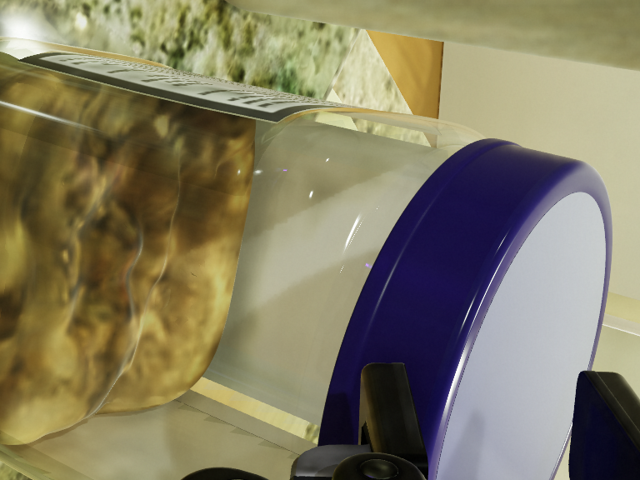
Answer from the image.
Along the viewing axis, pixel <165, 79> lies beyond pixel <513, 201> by 0.045 meters.
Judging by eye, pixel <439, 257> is 0.190 meters from the camera.
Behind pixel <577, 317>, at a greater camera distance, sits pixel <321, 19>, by 0.105 meters.
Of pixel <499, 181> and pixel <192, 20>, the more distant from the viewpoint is pixel <192, 20>.
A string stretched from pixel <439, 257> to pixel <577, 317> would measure 0.074 meters.
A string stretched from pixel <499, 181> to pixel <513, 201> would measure 0.008 meters.
